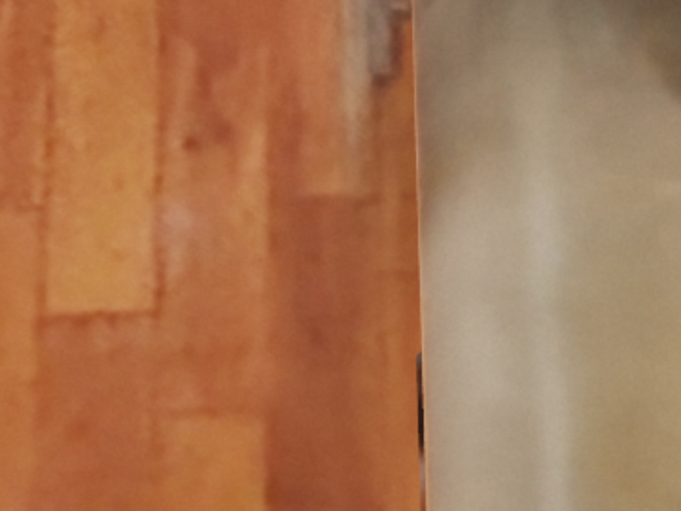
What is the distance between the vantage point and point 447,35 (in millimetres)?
1366

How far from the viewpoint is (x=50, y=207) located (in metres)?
2.505

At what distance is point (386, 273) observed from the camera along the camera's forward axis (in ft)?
8.133

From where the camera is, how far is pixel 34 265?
2.484 metres

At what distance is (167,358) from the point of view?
96.43 inches

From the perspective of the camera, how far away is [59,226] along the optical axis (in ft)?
8.196

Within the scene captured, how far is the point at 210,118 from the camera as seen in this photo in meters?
2.538

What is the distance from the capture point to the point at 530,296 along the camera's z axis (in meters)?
1.309
